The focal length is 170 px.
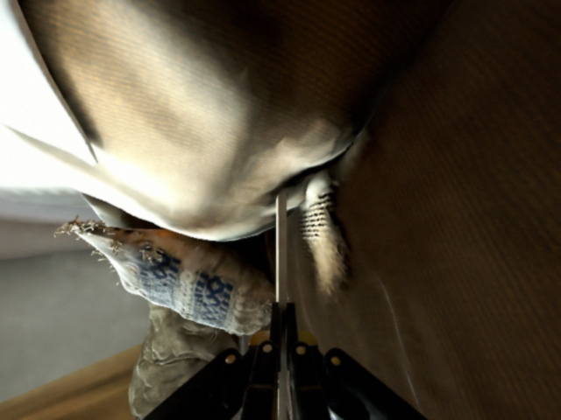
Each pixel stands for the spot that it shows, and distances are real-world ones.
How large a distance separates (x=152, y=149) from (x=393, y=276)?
0.247m

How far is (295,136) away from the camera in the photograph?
158 mm

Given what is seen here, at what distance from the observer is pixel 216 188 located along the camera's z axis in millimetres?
199

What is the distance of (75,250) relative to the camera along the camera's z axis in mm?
1096

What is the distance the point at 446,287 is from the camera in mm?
125

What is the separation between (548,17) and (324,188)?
18.7 centimetres

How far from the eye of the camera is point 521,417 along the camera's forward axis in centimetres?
9.9

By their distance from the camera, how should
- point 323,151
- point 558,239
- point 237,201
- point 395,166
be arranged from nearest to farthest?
point 558,239
point 395,166
point 323,151
point 237,201

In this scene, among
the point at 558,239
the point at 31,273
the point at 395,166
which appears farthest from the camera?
the point at 31,273

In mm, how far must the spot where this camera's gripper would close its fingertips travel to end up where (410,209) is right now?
136

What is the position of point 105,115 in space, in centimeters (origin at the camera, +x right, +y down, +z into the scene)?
(-13.4, -7.3, 13.3)

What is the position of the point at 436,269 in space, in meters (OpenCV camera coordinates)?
(0.117, 0.044, 0.129)

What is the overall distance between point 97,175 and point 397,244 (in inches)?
13.27

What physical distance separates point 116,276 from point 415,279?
5.185ft

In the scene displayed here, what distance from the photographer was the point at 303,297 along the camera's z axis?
0.281 m

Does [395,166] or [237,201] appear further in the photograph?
[237,201]

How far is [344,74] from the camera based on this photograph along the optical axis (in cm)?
12.2

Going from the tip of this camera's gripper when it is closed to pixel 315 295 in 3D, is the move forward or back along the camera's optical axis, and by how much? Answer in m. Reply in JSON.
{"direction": "forward", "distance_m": 0.120}

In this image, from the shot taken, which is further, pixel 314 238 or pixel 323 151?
pixel 314 238

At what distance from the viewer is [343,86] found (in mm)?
128

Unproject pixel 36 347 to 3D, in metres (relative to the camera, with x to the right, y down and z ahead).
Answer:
(-1.247, 0.705, 0.885)

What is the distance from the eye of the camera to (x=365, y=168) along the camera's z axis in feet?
0.618

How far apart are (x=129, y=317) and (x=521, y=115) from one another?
5.295 ft

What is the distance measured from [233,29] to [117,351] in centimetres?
156.5

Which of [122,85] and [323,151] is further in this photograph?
[323,151]

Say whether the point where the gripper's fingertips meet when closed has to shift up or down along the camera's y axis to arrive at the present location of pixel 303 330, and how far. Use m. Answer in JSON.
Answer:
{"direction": "down", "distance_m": 0.114}

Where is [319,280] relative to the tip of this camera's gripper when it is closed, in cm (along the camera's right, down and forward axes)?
(5.5, 1.9, 11.1)
